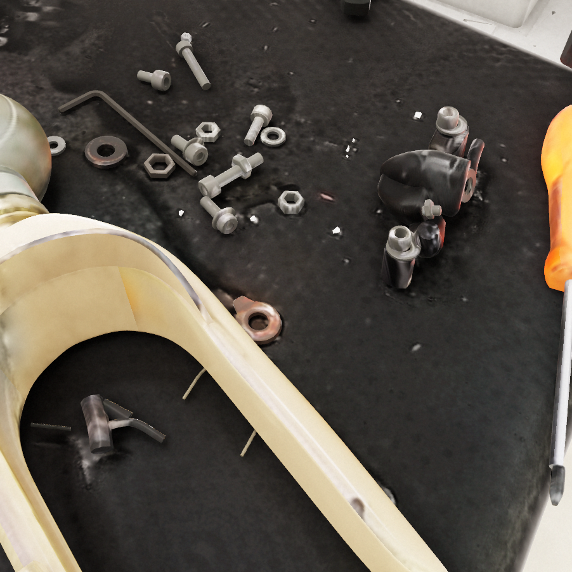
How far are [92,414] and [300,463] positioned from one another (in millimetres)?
82

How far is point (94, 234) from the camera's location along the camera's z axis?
25.3cm

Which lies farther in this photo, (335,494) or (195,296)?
(195,296)

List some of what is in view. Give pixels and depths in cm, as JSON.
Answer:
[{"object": "black caliper bracket", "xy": [438, 182], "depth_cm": 33.1}, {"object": "grey metal fitting", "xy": [101, 435], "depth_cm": 27.7}, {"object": "fork assembly", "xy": [59, 275], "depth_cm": 27.1}, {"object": "short silver bolt", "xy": [259, 120], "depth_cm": 38.1}, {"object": "allen key", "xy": [65, 109], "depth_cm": 38.4}, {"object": "small screw", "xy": [200, 155], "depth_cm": 36.8}]

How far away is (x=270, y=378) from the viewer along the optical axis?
247mm

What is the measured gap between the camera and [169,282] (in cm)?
26.4

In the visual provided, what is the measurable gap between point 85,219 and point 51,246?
0.032 meters

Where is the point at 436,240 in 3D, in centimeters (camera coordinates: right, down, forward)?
(6.1, -1.8, 31.6)

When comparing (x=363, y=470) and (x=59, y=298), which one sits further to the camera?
(x=59, y=298)

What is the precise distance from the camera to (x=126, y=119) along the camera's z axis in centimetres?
38.2

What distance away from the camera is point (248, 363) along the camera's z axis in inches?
9.80

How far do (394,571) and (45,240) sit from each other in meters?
0.148

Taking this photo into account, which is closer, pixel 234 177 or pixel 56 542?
pixel 56 542

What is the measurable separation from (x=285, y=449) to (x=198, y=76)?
22.2 cm

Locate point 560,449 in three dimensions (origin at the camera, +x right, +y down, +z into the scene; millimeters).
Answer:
(102, 60, 289)

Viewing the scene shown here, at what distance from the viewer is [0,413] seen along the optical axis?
26.7 cm

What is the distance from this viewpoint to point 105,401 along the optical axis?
289 mm

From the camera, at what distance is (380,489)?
9.14 inches
